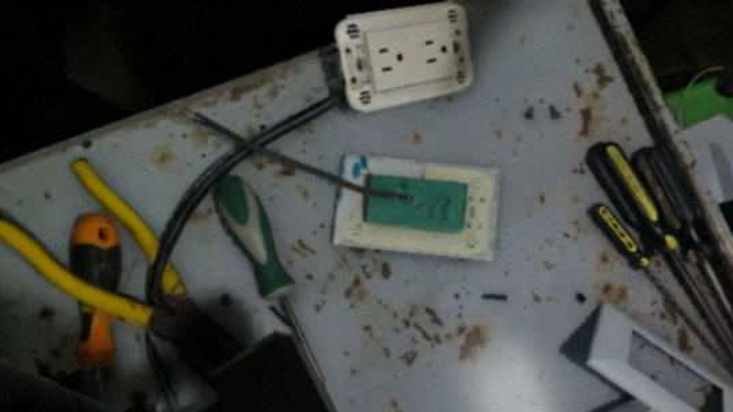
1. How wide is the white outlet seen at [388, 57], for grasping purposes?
6.4 cm
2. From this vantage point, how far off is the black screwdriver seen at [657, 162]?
42.2 cm
